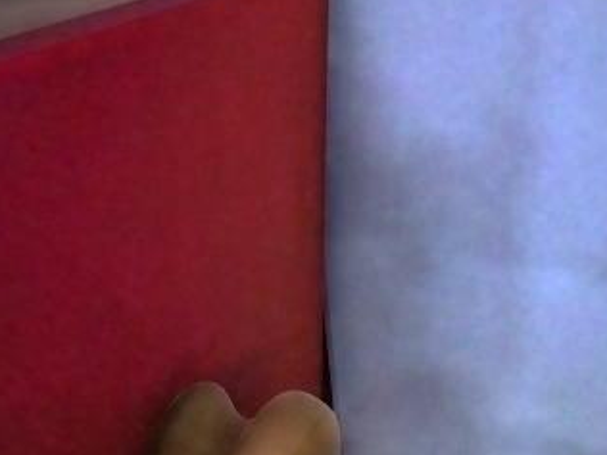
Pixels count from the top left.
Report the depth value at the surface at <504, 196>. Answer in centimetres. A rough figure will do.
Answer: 11
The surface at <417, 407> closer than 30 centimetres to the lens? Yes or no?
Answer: Yes.
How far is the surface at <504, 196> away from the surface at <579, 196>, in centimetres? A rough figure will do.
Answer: 1
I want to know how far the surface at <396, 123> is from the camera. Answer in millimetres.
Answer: 113
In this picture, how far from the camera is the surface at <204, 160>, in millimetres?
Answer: 86
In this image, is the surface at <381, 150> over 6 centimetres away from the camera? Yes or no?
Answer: Yes.
